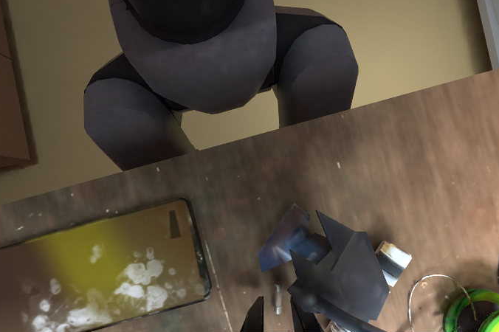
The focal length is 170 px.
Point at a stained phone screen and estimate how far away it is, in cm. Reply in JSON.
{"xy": [41, 302], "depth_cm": 11.6}
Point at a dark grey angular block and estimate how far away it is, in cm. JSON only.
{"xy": [354, 274], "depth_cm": 7.5}
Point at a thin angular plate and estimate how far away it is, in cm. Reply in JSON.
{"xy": [279, 247], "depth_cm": 11.4}
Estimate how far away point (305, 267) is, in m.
0.074
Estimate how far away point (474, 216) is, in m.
0.120
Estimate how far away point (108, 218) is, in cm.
11.6
